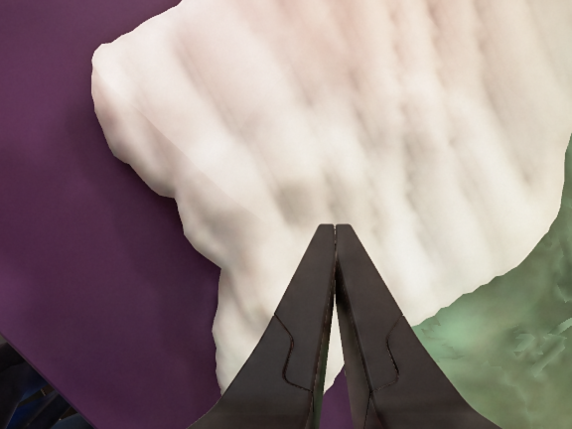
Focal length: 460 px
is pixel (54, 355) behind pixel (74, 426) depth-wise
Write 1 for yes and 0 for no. 0
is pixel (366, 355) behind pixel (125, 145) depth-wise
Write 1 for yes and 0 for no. 0
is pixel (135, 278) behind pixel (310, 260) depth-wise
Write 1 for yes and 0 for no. 1
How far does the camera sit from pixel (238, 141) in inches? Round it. 10
